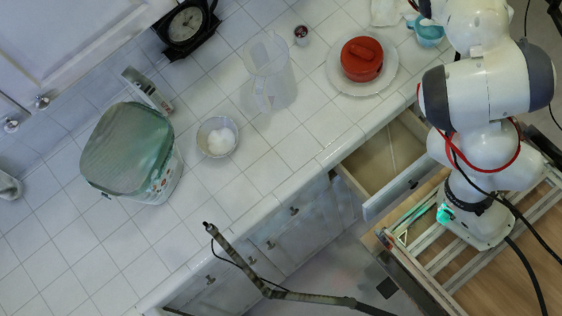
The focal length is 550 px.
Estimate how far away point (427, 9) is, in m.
1.026
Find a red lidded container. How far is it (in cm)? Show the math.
Location: (364, 66)
Edge pixels: (361, 35), (361, 82)
Size in the image = 82 - 35 = 47 px
Actual size: about 13.0 cm
Depth = focal length * actual size / size in the image = 550 * 13.0 / 47 = 152.1 cm
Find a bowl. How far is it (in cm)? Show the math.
Location: (217, 139)
Edge pixels: (217, 115), (217, 158)
Size in the image = 158 - 115 = 43 px
Actual size: about 12.1 cm
Depth = focal length * actual size / size in the image = 550 * 12.1 / 43 = 154.8 cm
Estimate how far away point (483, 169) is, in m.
0.998
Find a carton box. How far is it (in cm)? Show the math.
Location: (149, 92)
Edge pixels: (127, 68), (169, 114)
Size in the image = sqrt((169 - 127)^2 + (114 - 68)^2) = 62 px
Actual size: about 18.5 cm
Depth = focal length * actual size / size in the image = 550 * 18.5 / 62 = 164.1 cm
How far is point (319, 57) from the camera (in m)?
1.653
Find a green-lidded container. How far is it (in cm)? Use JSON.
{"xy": [136, 170], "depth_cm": 139.3}
